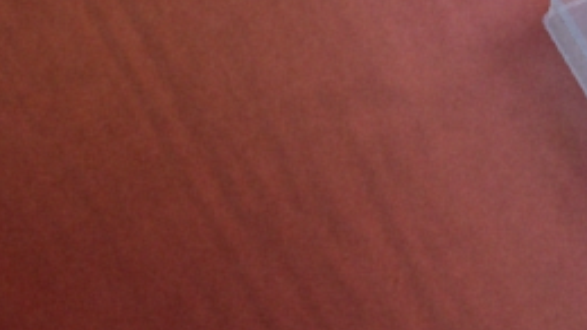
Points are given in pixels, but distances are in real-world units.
Input: how far is it point (x=398, y=71) to point (x=477, y=73)
Output: 1.8 centimetres.
Input: how far is it point (x=515, y=127) to point (x=215, y=44)
Output: 7.1 centimetres.
Input: how far is it point (x=414, y=301) to point (x=71, y=256)
Output: 7.5 centimetres.
Input: depth of point (x=10, y=96)
Output: 56.9 centimetres.
Input: Could you estimate how far point (x=215, y=44) is from the camera?
Output: 57.6 centimetres.
Input: what is distance of point (x=515, y=127) to the camera
Output: 56.5 centimetres.
Input: Estimate the camera's range to point (x=477, y=73).
Output: 57.2 centimetres.
Input: Is point (x=398, y=71) more distant from the camera than 90 centimetres? Write 1 for yes and 0 for no.
Output: 0
